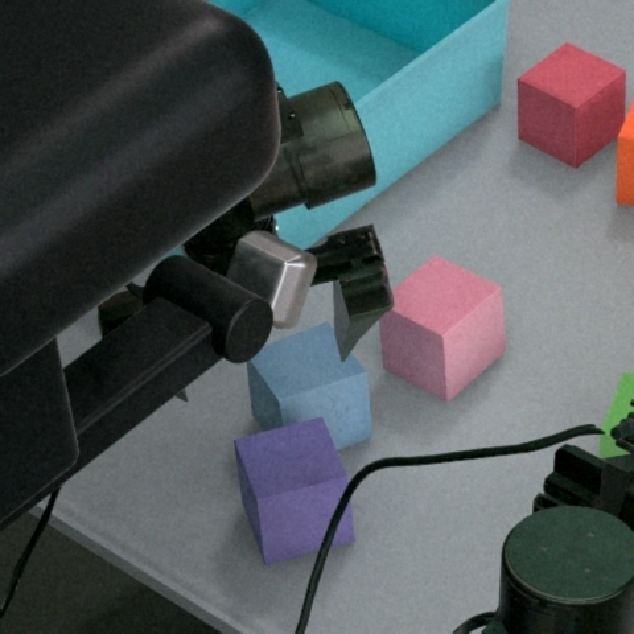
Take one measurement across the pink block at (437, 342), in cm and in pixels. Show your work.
Real size ≈ 8.5 cm
Endpoints: (416, 385), (472, 273)
Apparent size = √((472 − 416)² + (385 − 273)²) = 125 px
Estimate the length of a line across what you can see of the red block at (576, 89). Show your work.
Real size ≈ 8.2 cm
Endpoints: (545, 153), (594, 54)
Apparent size = √((594 − 545)² + (153 − 54)²) = 110 px
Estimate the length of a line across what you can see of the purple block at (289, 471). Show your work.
Real size ≈ 8.3 cm
Endpoints: (278, 428), (312, 553)
Apparent size = √((312 − 278)² + (553 − 428)²) = 130 px
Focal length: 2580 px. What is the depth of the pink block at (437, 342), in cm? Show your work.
Depth = focal length × real size / apparent size = 2580 × 8.5 / 125 = 175.4 cm
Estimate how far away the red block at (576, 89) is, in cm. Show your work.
Depth = focal length × real size / apparent size = 2580 × 8.2 / 110 = 192.3 cm
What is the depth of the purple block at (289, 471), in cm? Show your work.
Depth = focal length × real size / apparent size = 2580 × 8.3 / 130 = 164.7 cm
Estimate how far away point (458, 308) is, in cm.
172.6
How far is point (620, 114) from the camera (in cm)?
194.7
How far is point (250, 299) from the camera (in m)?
1.287
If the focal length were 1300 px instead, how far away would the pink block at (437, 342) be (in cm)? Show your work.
Depth = focal length × real size / apparent size = 1300 × 8.5 / 125 = 88.4 cm
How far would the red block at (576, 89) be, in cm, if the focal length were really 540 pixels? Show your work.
Depth = focal length × real size / apparent size = 540 × 8.2 / 110 = 40.3 cm
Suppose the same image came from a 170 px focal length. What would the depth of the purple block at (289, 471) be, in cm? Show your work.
Depth = focal length × real size / apparent size = 170 × 8.3 / 130 = 10.9 cm
